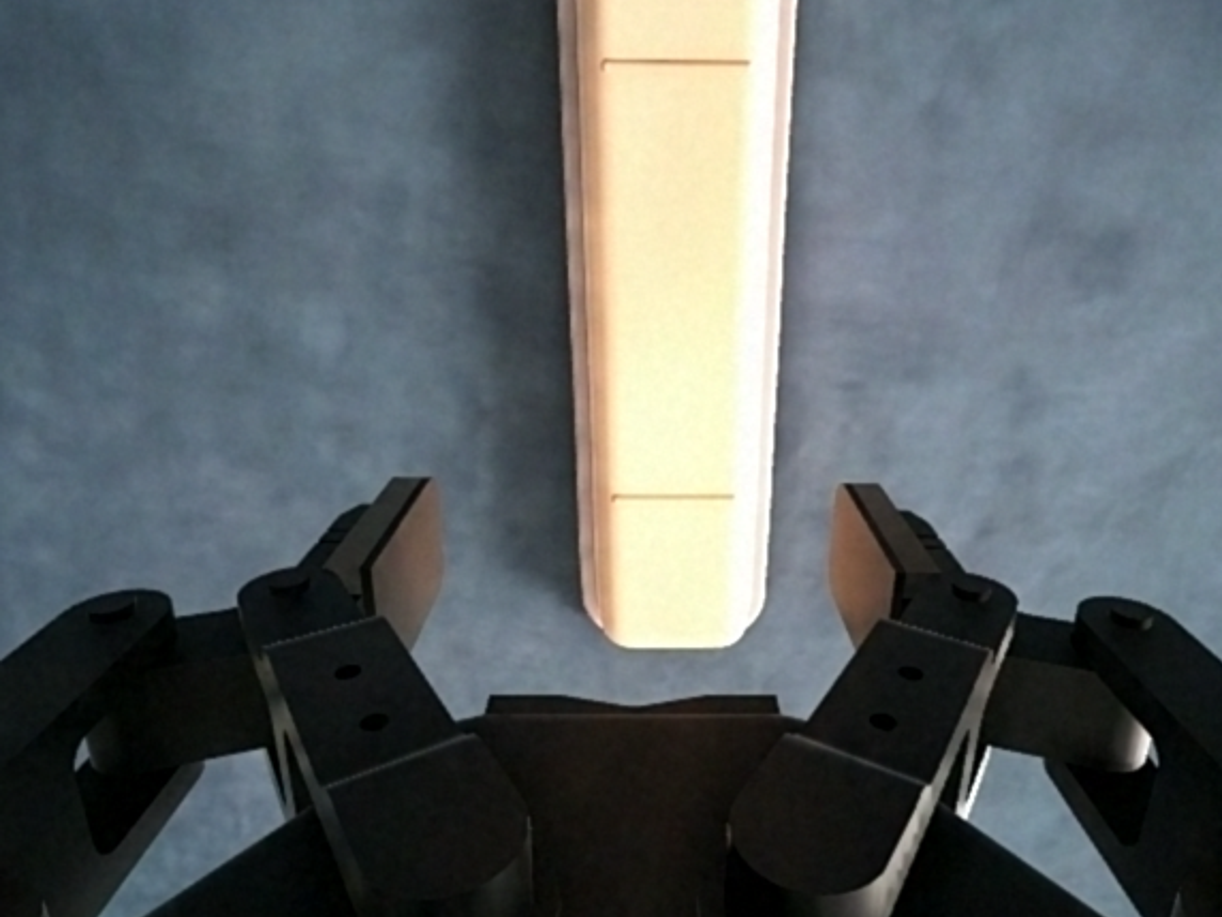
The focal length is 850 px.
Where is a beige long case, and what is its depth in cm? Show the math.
Position in the image: (682, 345)
Opposite edges: (566, 220), (784, 220)
Apparent size = 784 - 566 = 218 px
Real size: about 5.2 cm
Depth = focal length * real size / apparent size = 850 * 5.2 / 218 = 20.3 cm
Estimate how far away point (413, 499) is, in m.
0.137
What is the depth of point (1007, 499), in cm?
24.0
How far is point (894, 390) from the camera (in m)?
0.228
